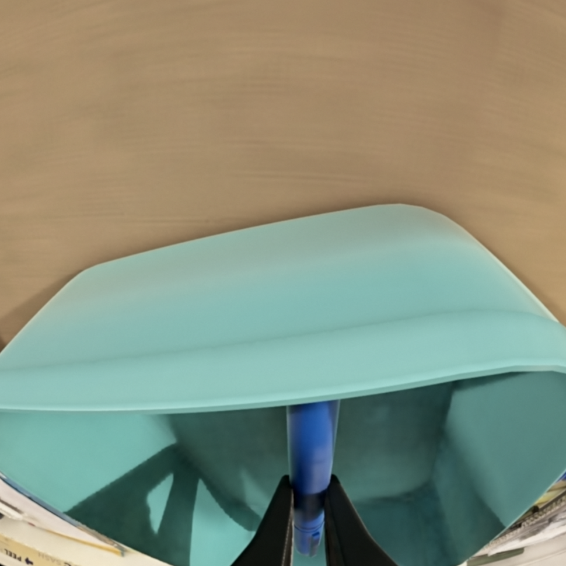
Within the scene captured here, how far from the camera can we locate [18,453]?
6.3 cm

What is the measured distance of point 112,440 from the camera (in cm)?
9.6

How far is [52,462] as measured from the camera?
7.2 cm

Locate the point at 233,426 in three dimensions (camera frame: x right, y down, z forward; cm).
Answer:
(-1.7, 4.9, 11.6)

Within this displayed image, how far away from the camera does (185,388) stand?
1.24 inches

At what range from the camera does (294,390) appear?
1.12 inches

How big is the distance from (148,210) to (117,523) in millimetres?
96

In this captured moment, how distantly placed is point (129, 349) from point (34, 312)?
3.27 inches

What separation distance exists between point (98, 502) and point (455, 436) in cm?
11.8

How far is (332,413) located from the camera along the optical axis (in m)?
0.067

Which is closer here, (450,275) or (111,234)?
(450,275)

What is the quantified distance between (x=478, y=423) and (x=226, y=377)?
84 millimetres

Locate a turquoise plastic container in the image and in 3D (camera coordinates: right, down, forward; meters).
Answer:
(203, 343), at (-0.009, 0.006, 0.037)

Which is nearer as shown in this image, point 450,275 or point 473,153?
point 450,275

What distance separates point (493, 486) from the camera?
0.242ft

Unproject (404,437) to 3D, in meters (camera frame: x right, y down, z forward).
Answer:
(0.044, 0.057, 0.118)

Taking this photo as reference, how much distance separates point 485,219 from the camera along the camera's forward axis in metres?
0.071
